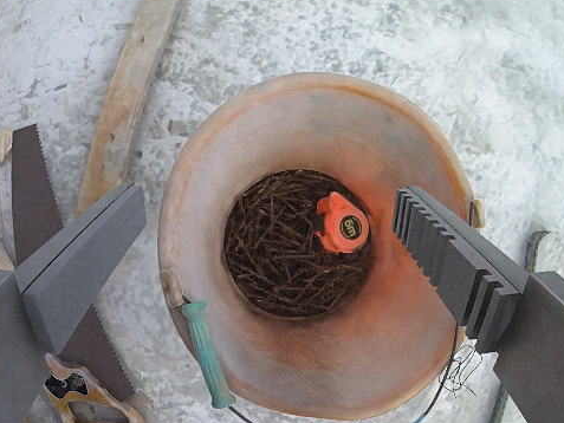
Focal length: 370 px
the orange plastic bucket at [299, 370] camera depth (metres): 0.324
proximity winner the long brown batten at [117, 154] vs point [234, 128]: point [234, 128]
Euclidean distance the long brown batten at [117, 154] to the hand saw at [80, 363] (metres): 0.277
